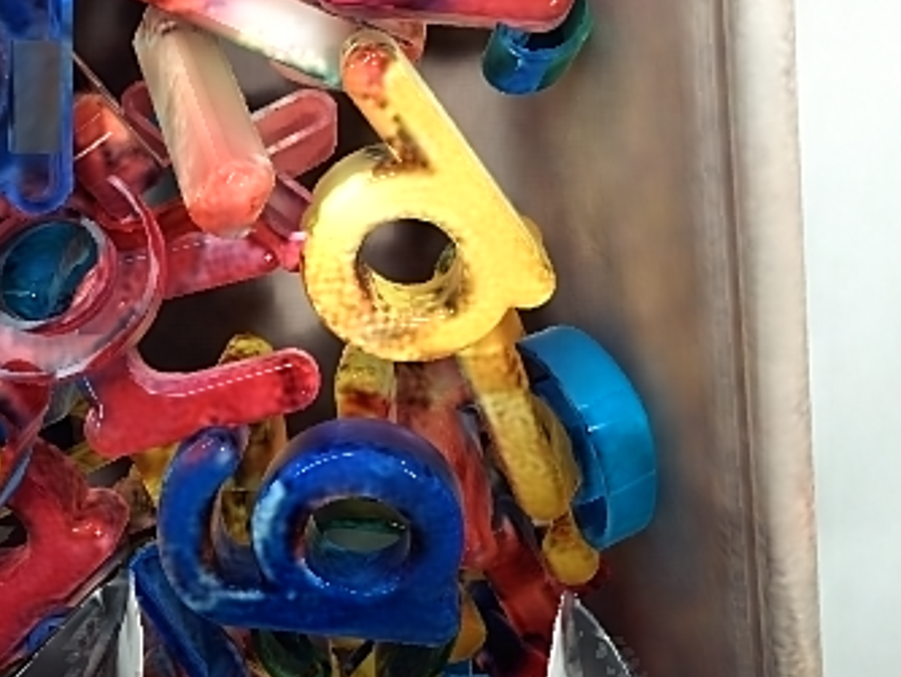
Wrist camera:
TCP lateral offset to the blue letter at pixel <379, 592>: 3 mm right
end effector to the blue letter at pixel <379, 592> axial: 9 mm
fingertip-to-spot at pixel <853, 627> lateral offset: 70 mm right
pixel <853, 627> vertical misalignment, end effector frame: 41 mm down
